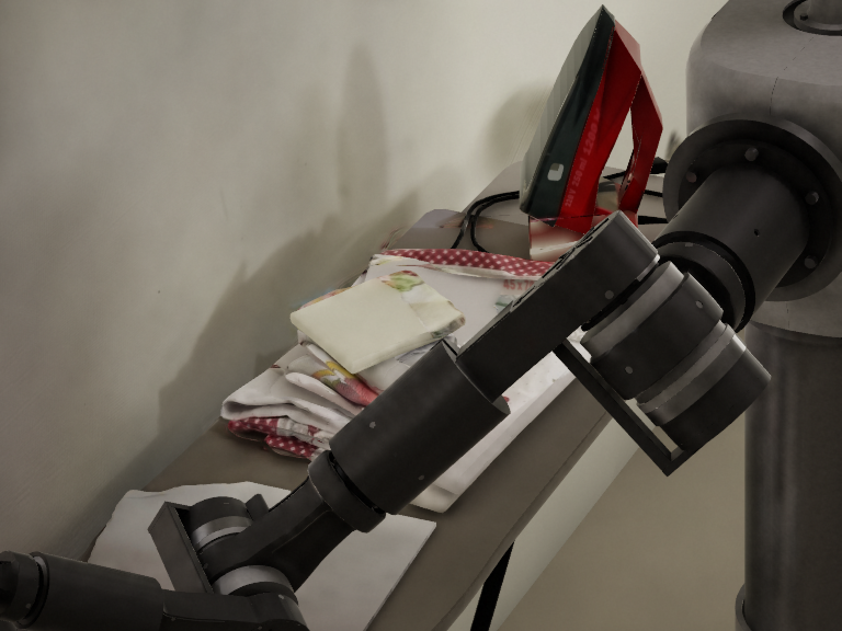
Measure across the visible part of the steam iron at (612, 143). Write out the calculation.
Actual size ≈ 14.8 cm
Edges: (538, 124), (655, 154)
Apparent size = √((655 − 538)² + (154 − 124)²) = 121 px
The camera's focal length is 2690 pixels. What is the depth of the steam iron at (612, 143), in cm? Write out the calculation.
Distance = focal length × actual size / apparent size = 2690 × 14.8 / 121 = 329.0 cm
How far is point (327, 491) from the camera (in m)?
2.15
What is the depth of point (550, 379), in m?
3.00
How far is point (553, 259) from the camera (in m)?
3.29
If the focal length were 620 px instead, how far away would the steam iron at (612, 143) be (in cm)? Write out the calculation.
Distance = focal length × actual size / apparent size = 620 × 14.8 / 121 = 75.8 cm
